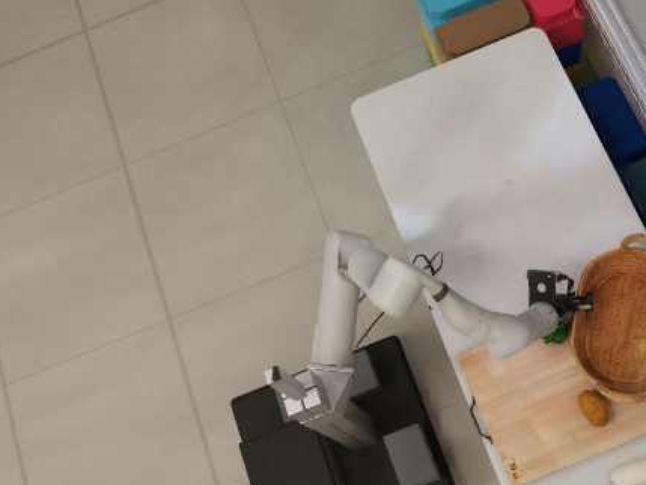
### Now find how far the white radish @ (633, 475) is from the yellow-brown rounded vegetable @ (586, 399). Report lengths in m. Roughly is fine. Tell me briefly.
Close to 0.2 metres.

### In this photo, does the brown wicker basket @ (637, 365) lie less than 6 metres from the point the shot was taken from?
yes

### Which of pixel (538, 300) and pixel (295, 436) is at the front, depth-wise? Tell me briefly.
Going with pixel (538, 300).

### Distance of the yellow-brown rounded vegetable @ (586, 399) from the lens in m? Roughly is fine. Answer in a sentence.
Its depth is about 2.2 metres.

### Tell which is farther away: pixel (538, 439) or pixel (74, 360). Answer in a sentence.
That would be pixel (74, 360).

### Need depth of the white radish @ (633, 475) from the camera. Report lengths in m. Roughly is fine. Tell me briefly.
2.2 metres from the camera.

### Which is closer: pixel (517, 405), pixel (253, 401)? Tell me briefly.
Pixel (517, 405), it seems.

